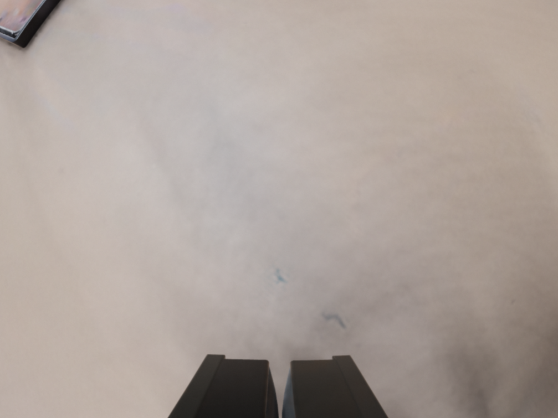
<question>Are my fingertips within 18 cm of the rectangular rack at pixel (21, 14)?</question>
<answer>nope</answer>
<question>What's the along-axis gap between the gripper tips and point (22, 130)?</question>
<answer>Approximately 9.4 cm.</answer>
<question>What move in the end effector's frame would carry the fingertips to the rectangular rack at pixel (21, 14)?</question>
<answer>In the tool frame, the offset from the fingertips to the rectangular rack at pixel (21, 14) is 19.7 cm to the left, 21.2 cm up and 8.9 cm forward.</answer>
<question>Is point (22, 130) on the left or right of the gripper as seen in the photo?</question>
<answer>Left, as far as I can tell.</answer>
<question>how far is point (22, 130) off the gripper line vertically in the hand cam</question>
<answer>It's 10.9 cm up.</answer>
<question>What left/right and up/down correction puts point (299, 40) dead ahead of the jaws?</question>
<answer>Move the gripper 1.2 cm to the right and 14.9 cm up.</answer>
